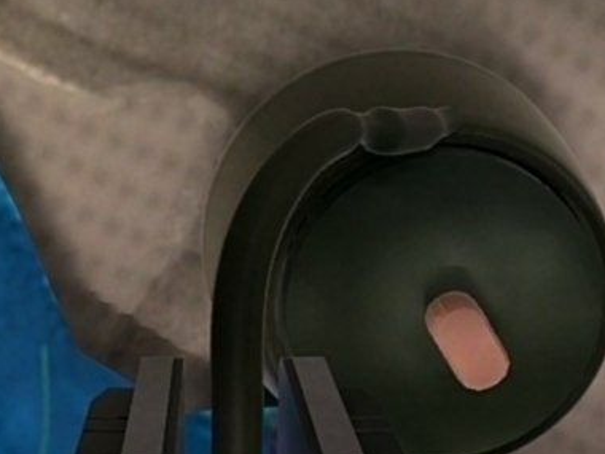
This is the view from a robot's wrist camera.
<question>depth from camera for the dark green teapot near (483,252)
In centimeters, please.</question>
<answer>It's roughly 21.0cm from the lens.</answer>
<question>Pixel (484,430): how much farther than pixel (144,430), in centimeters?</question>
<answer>Pixel (484,430) is 8.7cm farther back.</answer>
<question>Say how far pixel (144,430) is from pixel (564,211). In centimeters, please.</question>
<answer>I'd say 11.2cm.</answer>
